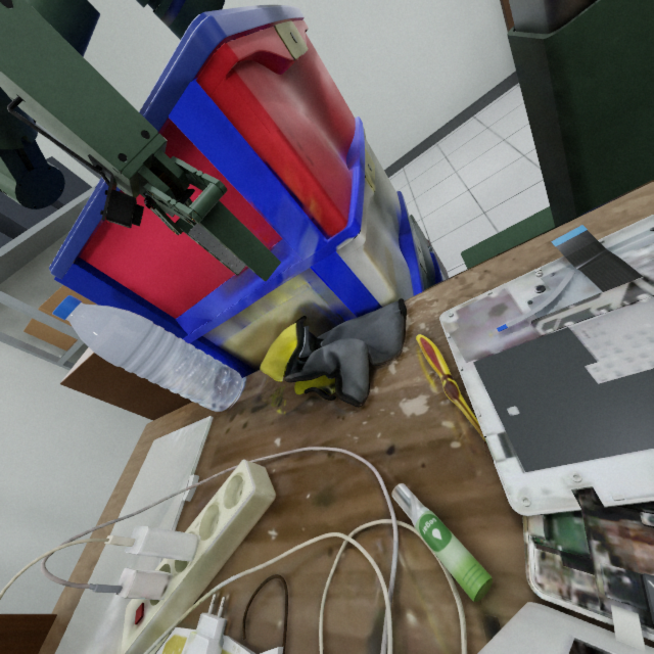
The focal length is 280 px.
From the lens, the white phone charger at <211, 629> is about 28.5 centimeters away.
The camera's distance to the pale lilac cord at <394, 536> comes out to 23.2 centimeters.
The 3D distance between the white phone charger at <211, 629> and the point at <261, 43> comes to 61.6 centimeters.
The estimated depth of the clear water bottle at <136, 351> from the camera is 43.8 centimeters.
